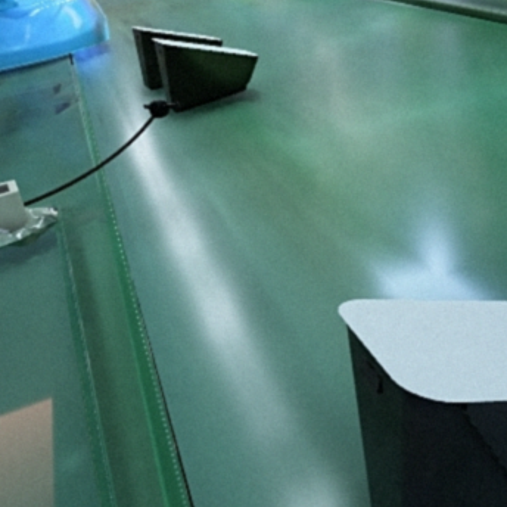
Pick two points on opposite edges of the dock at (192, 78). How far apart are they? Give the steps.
True span ≈ 5.9 cm
Edges: (160, 75), (245, 85)
Apparent span = √((245 - 160)² + (85 - 75)²) = 86 px
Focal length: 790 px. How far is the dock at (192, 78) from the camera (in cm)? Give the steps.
Distance = focal length · true span / apparent span = 790 · 5.9 / 86 = 54.2 cm
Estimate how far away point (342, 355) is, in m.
0.232
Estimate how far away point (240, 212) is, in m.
0.352
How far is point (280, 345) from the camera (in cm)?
24.3
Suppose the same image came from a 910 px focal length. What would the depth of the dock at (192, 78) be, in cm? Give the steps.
Distance = focal length · true span / apparent span = 910 · 5.9 / 86 = 62.4 cm
